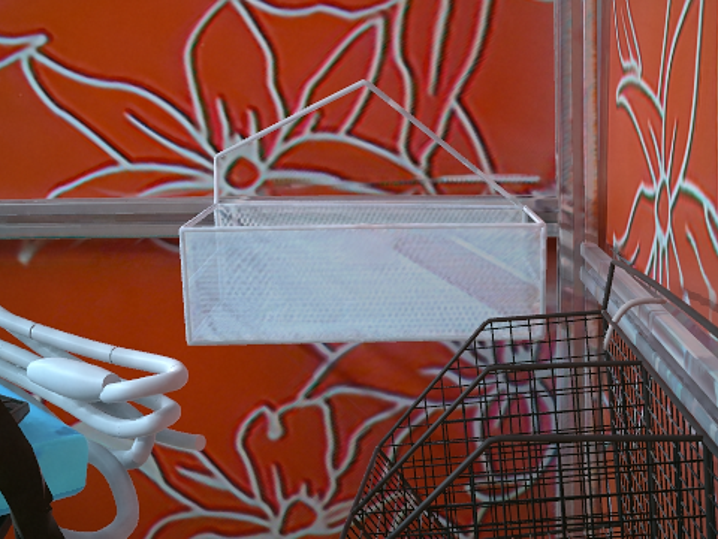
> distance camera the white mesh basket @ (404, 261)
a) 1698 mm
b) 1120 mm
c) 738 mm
c
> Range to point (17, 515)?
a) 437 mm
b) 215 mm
b
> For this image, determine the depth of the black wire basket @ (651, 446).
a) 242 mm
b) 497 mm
b
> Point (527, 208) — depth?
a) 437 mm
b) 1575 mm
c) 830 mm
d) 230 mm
c
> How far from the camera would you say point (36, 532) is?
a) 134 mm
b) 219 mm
b
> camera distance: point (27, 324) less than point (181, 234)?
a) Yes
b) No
a
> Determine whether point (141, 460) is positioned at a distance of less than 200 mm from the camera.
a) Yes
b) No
b
